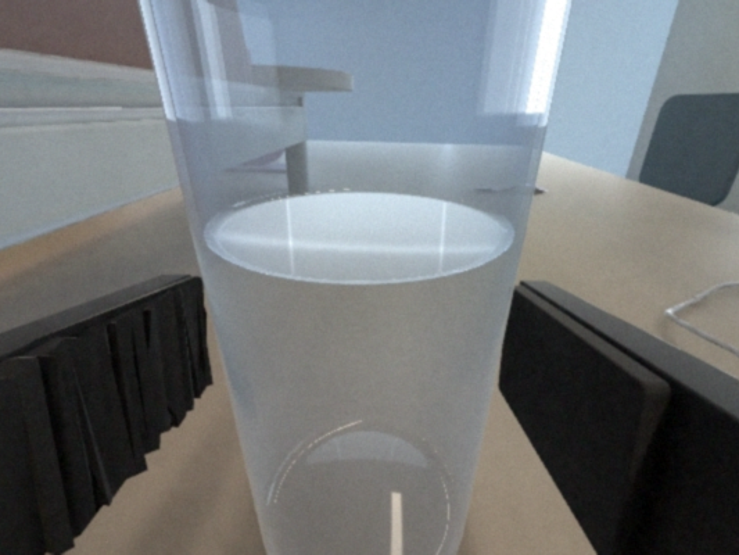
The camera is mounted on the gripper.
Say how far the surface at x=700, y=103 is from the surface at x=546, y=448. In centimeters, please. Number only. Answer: 196.7
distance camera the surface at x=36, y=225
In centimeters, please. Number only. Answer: 13.6
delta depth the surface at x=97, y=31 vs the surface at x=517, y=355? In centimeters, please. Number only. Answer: 9.5
